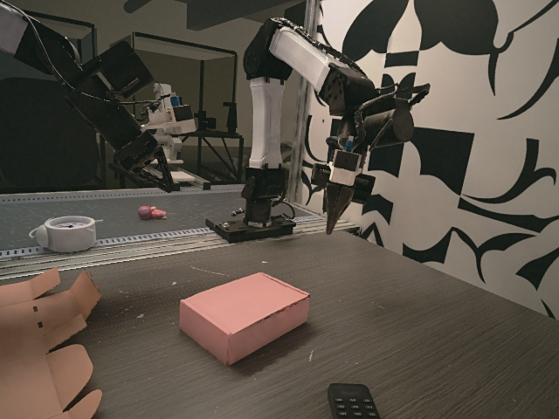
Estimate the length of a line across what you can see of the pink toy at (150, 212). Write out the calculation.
Physical size ≈ 6.7 cm
Edge pixels: (138, 212), (165, 214)
Apparent size = √((165 - 138)² + (214 - 212)²) = 27 px
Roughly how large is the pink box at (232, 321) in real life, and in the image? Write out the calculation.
Physical size ≈ 17.1 cm
Edge pixels: (192, 337), (306, 292)
Apparent size = √((306 - 192)² + (337 - 292)²) = 123 px
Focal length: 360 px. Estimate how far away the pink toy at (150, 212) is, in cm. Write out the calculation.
Depth = focal length · physical size / apparent size = 360 · 6.7 / 27 = 89.3 cm
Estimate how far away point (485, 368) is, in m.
0.461
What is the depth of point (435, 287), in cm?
68.3
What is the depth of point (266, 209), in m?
0.852
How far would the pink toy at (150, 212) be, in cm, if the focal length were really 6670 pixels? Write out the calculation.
Depth = focal length · physical size / apparent size = 6670 · 6.7 / 27 = 1655.1 cm
